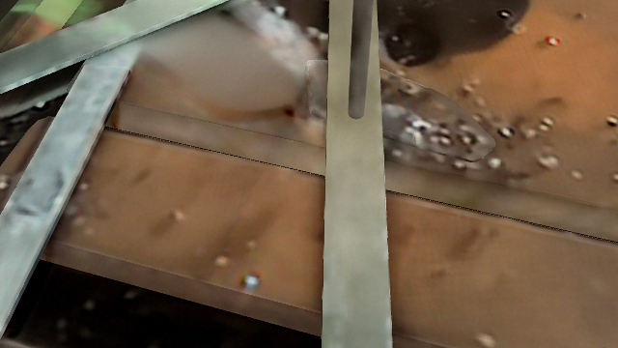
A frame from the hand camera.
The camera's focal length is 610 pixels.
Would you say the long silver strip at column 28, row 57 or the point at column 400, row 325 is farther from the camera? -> long silver strip at column 28, row 57
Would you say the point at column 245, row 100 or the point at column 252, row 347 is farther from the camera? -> point at column 245, row 100
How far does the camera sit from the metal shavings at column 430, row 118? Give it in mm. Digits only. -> 223
